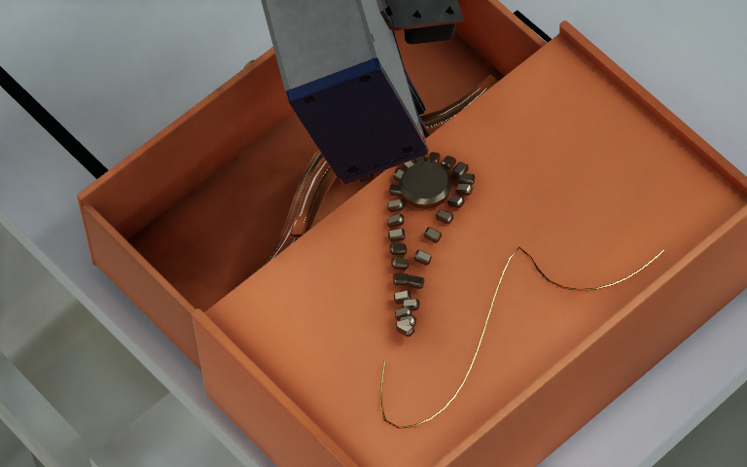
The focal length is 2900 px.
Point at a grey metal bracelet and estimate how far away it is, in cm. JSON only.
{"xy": [432, 180], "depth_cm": 140.4}
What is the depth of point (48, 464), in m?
2.048
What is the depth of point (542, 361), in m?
1.362
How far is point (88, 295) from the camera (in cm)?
147.6
